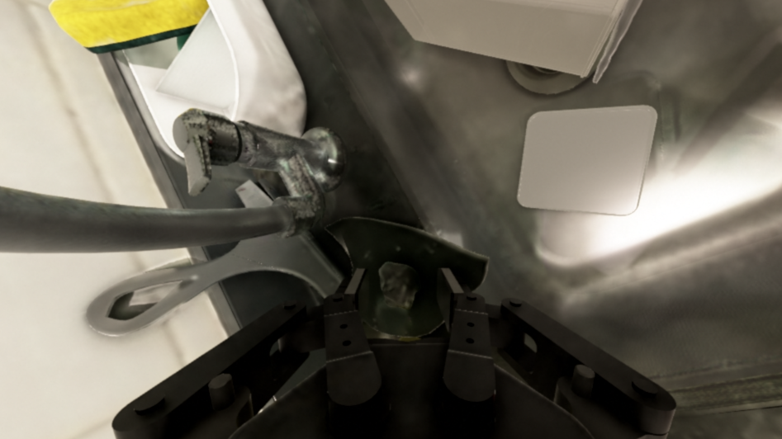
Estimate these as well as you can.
To line the gripper up with the point at (692,323), it needs to move 21.1 cm to the right.
To line the gripper up with the light grey lid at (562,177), it needs to move 16.7 cm to the right.
To line the gripper up with the grey utensil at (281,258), it needs to move 10.0 cm to the left.
To line the gripper up with the point at (272,124), it needs to move 9.6 cm to the left.
The forward offset of the grey utensil from the gripper's fingertips along the approach axis is 5.8 cm.
